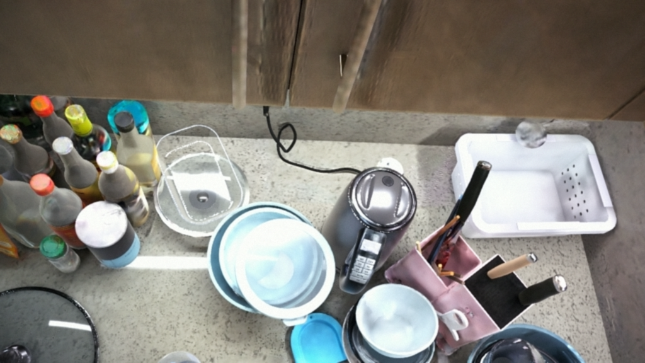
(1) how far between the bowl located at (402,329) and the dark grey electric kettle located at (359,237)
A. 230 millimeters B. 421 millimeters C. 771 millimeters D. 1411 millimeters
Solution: A. 230 millimeters
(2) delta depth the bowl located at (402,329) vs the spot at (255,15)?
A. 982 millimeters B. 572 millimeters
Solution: B. 572 millimeters
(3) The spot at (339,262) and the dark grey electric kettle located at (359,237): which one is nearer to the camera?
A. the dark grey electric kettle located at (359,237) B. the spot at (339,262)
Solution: A. the dark grey electric kettle located at (359,237)
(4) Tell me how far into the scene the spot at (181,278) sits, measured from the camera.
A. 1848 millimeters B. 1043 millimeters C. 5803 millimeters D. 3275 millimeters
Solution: B. 1043 millimeters
